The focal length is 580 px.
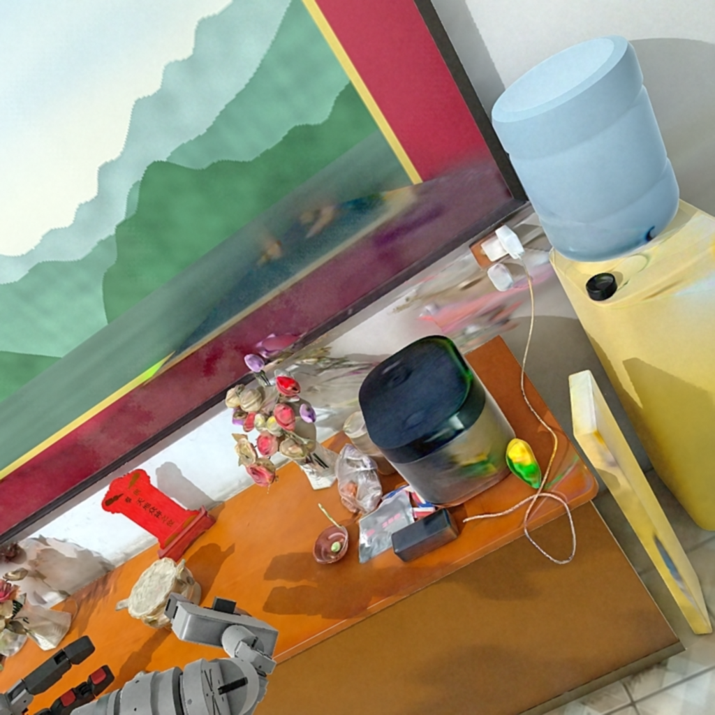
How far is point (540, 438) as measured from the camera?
126.1 centimetres

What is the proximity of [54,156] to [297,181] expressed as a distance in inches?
19.13

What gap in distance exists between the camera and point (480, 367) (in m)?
1.534

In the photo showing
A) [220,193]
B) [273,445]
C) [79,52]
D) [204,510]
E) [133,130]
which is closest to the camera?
[79,52]

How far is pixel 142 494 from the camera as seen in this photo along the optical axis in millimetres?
1614

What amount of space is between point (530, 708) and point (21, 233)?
1772mm

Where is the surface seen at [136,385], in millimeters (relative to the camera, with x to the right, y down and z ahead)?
(-561, 72, 1462)

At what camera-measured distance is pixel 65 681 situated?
161.8cm

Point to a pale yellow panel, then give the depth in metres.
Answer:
[585, 409], 1.131 metres

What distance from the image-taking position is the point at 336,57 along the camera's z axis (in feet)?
3.677

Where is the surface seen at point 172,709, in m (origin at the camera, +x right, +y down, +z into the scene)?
(-0.189, 0.360, 0.590)

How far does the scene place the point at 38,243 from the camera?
1.238m

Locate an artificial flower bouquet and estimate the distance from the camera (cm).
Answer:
(292, 426), 130.2 cm

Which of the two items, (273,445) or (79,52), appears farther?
(273,445)

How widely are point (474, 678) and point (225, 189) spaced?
134.5 cm

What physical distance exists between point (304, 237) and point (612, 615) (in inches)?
46.38

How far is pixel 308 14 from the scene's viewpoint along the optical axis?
3.529 ft

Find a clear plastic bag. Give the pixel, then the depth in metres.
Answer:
(352, 483), 1.421 metres

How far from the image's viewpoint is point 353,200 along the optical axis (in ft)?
4.192

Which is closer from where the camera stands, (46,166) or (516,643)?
(46,166)

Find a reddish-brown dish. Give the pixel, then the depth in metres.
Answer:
(322, 551), 1.384 metres
